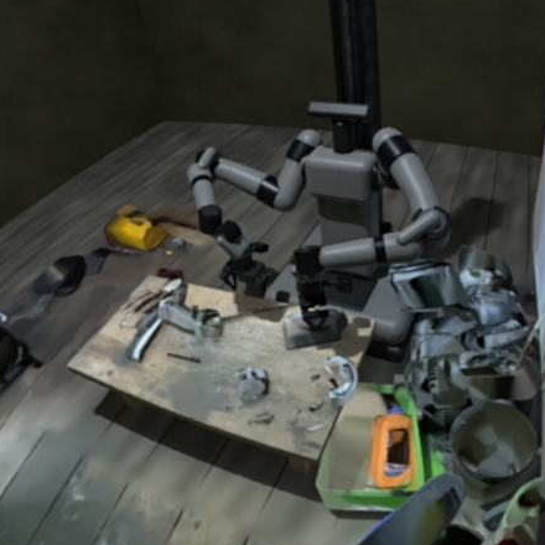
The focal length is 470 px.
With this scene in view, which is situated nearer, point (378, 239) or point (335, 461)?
point (378, 239)

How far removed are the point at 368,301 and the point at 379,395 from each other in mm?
296

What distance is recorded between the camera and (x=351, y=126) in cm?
118.2

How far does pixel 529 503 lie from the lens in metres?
0.637

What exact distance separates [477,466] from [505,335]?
37.2cm

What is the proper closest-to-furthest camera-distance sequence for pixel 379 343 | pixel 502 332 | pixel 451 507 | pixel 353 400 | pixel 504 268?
pixel 451 507, pixel 502 332, pixel 353 400, pixel 379 343, pixel 504 268

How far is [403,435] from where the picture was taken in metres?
1.199

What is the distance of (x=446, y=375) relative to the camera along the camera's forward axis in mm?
1020

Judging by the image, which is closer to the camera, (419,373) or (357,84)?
(357,84)

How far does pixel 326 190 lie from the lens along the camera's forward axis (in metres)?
1.269

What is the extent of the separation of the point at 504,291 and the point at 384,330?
0.376 m

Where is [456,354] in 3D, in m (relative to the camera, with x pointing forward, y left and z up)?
(1.128, -0.470, -0.218)

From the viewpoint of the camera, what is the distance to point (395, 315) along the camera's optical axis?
132.2 cm

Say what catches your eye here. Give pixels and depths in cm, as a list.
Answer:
- yellow container [134, 231]: 212.4 cm
- grey mechanical component [204, 320]: 131.7 cm
- bucket [479, 432]: 110.6 cm

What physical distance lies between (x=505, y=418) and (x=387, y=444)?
31.4 centimetres

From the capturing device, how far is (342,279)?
117.5 cm

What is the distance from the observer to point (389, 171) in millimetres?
1089

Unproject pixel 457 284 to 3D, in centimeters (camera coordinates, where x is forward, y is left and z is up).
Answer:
(128.0, -53.5, -3.8)
